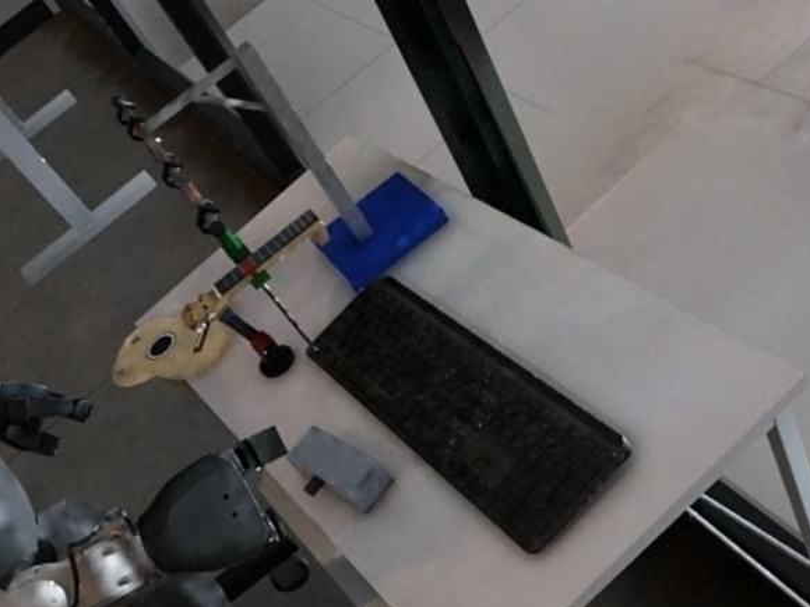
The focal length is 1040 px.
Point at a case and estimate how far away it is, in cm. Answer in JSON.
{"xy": [355, 468], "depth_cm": 99.0}
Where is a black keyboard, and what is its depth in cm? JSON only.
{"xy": [483, 427], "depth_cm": 98.3}
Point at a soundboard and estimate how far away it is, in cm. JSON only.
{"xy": [175, 346], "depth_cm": 131.1}
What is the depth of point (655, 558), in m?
1.682
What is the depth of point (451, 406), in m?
1.017
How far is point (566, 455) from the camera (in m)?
0.915
